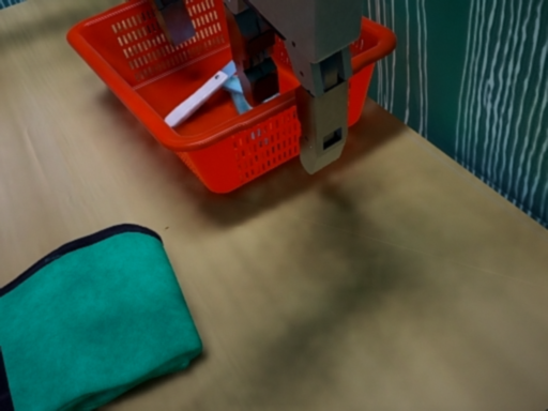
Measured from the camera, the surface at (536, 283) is 47cm away.
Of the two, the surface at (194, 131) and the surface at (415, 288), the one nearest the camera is the surface at (415, 288).
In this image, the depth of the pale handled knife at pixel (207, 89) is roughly 72cm.
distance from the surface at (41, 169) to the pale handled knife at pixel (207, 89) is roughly 22cm
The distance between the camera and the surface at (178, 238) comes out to 58cm.
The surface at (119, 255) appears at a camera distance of 51cm.
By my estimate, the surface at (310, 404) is 43cm from the camera.
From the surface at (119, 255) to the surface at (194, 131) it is 23cm.
